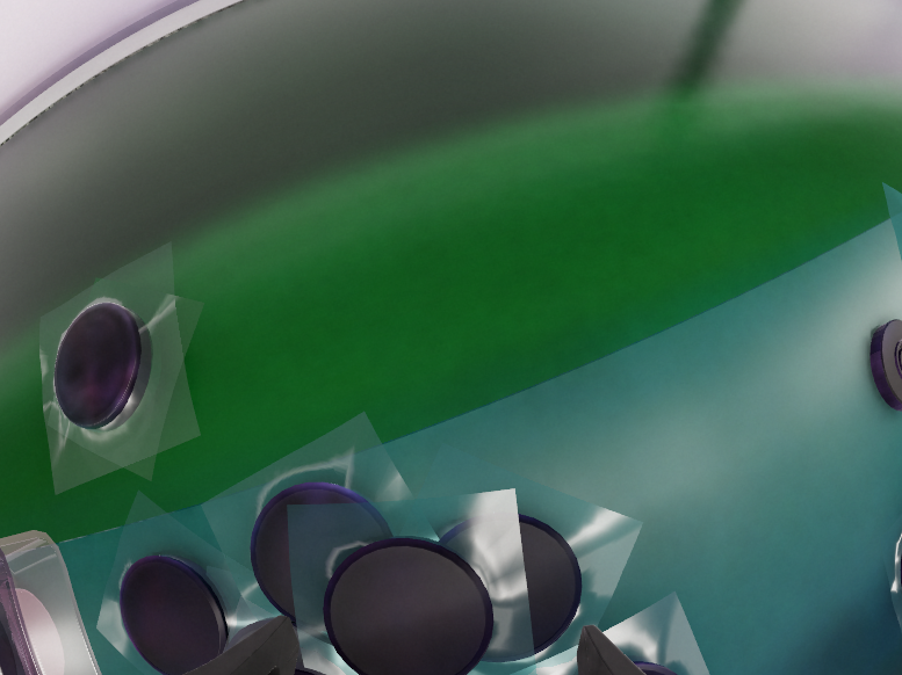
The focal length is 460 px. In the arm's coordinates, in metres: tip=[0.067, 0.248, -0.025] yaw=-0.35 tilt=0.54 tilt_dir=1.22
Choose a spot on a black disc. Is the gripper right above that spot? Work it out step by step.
Black disc: at (363, 580)
Going straight down, the gripper lands at: (442, 604)
Offset right in the picture ≈ -0.028 m
Offset up in the picture ≈ 0.008 m
Picture right, in the arm's axes = (cos(yaw), sin(yaw)) = (cos(-0.35), sin(-0.35)) = (0.939, -0.343)
Picture up, in the arm's axes = (-sin(yaw), cos(yaw)) = (0.343, 0.939)
Move = offset right × picture right + offset up × picture up = -0.028 × (0.939, -0.343) + 0.008 × (0.343, 0.939) = (-0.024, 0.017) m
New position = tip + move = (0.067, 0.248) + (-0.024, 0.017) = (0.043, 0.265) m
Distance to move = √((-0.024)² + 0.017²) = 0.029 m
Lined up (within 0.02 m)? 0.029 ≥ 0.02, so no
